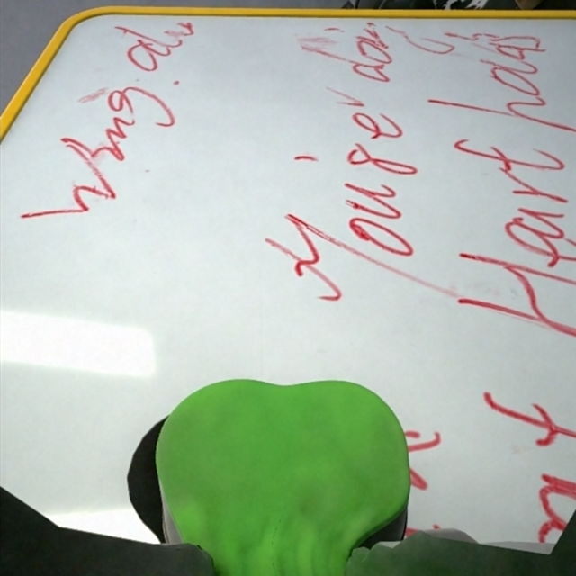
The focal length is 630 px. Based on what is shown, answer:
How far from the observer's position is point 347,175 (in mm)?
231

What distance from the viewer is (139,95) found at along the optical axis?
26.9cm

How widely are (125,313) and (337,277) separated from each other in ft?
0.22

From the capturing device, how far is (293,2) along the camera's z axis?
581mm

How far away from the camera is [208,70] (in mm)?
282

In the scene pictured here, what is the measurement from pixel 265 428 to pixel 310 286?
108 millimetres

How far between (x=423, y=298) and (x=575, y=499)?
0.07m

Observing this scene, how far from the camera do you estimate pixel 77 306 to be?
19.3 cm

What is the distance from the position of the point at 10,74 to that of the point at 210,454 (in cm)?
59.0

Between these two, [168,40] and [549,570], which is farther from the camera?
[168,40]

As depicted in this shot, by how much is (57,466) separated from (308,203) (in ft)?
0.38

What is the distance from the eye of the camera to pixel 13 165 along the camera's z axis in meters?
0.24

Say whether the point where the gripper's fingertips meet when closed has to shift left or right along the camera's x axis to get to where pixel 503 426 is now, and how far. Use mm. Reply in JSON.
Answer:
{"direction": "right", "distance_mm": 57}

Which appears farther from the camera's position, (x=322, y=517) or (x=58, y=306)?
(x=58, y=306)

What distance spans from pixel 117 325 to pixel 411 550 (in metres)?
0.16

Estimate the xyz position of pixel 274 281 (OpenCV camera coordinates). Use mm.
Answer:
(-4, -2, 198)

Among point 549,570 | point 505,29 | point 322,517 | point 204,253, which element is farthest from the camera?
point 505,29

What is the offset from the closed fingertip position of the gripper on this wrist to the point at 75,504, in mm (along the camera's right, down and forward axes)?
(-50, 23, 75)

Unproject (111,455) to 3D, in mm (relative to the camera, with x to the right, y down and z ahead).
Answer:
(-45, 43, 160)

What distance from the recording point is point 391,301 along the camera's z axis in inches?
7.52

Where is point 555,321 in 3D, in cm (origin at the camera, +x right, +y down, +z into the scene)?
(7.8, 1.0, 18.4)

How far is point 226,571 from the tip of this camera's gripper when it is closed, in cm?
0.8

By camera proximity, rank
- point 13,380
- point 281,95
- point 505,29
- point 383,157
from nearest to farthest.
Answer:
point 13,380 < point 383,157 < point 281,95 < point 505,29

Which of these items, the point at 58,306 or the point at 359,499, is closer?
the point at 359,499

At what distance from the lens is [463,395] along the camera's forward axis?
0.17m

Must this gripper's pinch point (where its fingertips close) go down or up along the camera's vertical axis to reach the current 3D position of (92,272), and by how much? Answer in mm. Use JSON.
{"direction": "up", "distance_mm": 35}

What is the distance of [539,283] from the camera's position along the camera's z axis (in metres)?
0.19
